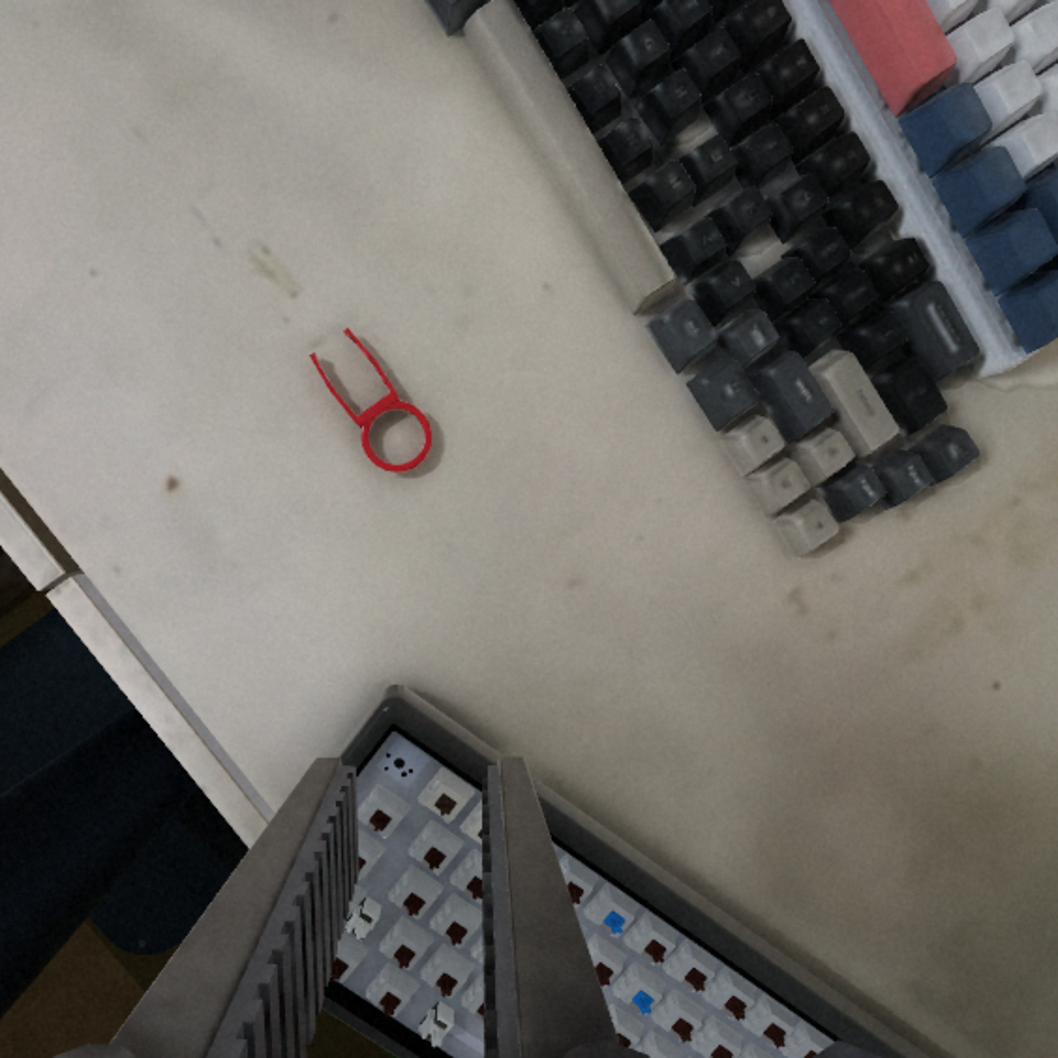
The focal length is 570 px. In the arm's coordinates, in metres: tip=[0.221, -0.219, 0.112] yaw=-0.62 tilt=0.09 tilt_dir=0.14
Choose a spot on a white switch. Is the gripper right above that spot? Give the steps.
White switch: pixel (445, 803)
Where the gripper would land: (429, 653)
Gap right in the picture ≈ 0.006 m
Gap up in the picture ≈ -0.046 m
Picture right, in the arm's axes = (cos(yaw), sin(yaw)) = (cos(-0.62), sin(-0.62)) = (0.814, -0.581)
Picture up, in the arm's axes = (-sin(yaw), cos(yaw)) = (0.581, 0.814)
Move = gap right × picture right + gap up × picture up = 0.006 × (0.814, -0.581) + (-0.046) × (0.581, 0.814) = (-0.022, -0.041) m
New position = tip + move = (0.221, -0.219) + (-0.022, -0.041) = (0.199, -0.260) m
Length of the move = √((-0.022)² + (-0.041)²) = 0.047 m
Lined up (within 0.02 m)? 0.047 ≥ 0.02, so no
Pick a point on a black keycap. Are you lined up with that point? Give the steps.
Black keycap: pixel (920, 408)
Where the gripper would land: (429, 653)
Gap right in the picture ≈ 0.187 m
Gap up in the picture ≈ 0.094 m
Picture right, in the arm's axes = (cos(yaw), sin(yaw)) = (cos(-0.62), sin(-0.62)) = (0.814, -0.581)
Picture up, in the arm's axes = (-sin(yaw), cos(yaw)) = (0.581, 0.814)
Move = gap right × picture right + gap up × picture up = 0.187 × (0.814, -0.581) + 0.094 × (0.581, 0.814) = (0.207, -0.032) m
New position = tip + move = (0.221, -0.219) + (0.207, -0.032) = (0.428, -0.251) m
Length of the move = √(0.207² + (-0.032)²) = 0.209 m
Lined up (within 0.02 m)? 0.209 ≥ 0.02, so no
